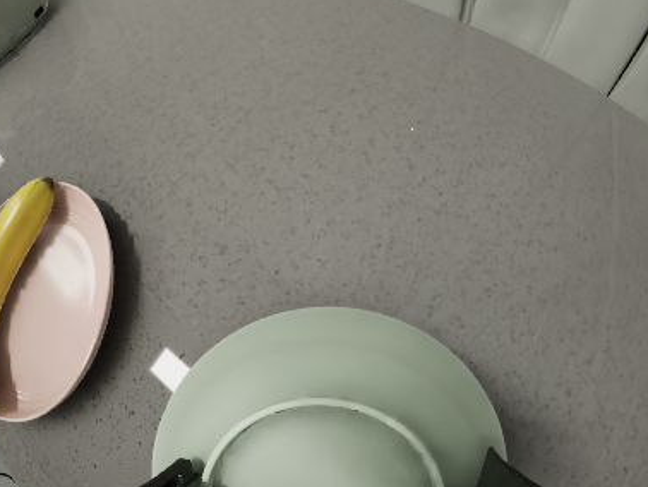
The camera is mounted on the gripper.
point (621, 335) depth value - 20.1 centimetres
depth of the banana @ (16, 228) - 21.4 centimetres
distance from camera to point (174, 196) - 26.4 centimetres
camera-to-point (571, 438) distance - 17.8 centimetres
camera depth of point (228, 127) - 28.9 centimetres
point (474, 234) camera distance - 24.0 centimetres
farthest of point (74, 455) and point (206, 415) - point (74, 455)
distance point (228, 127) to point (571, 438) - 34.3 centimetres
